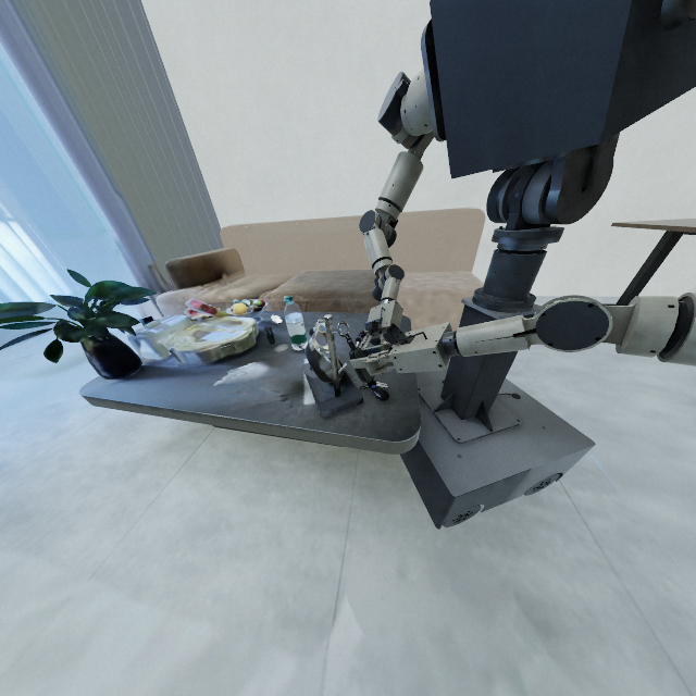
> Less than 70 inches from the camera: is that where the water bottle at column 291, row 311 is? Yes or no?
Yes.
> Depth reading at the low round container at column 198, row 358? No need to be exact.
Approximately 31 inches.
> What's the distance between the low round container at column 198, row 358 and the water bottle at column 291, row 311? No need to be exact.
Approximately 16 inches.
> Roughly how far is the surface at column 335, row 394 from the key stand at column 332, row 386 in the actual scene? No need to be exact.
Approximately 2 inches.
> which of the surface at column 597, row 11 and the key stand at column 332, row 386 does the camera see from farther away
The key stand at column 332, row 386.
> Depth reading at the surface at column 527, row 442? No need to be exact.
Approximately 25 inches.
